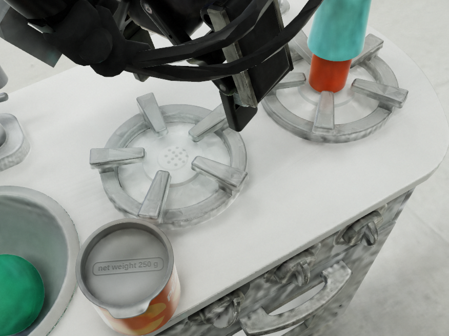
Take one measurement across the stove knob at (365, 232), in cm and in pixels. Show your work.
True size ≈ 3.9 cm
Endpoints: (351, 245), (383, 216)
Size in pixels = √((383 - 351)² + (245 - 216)²) = 43 px
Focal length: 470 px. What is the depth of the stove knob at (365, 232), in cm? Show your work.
Depth = focal length × true size / size in pixels = 470 × 3.9 / 43 = 42.6 cm
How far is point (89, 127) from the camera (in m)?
0.46
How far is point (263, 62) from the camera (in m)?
0.23
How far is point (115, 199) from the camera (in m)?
0.40
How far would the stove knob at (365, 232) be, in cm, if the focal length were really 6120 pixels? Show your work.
Depth = focal length × true size / size in pixels = 6120 × 3.9 / 43 = 555.1 cm
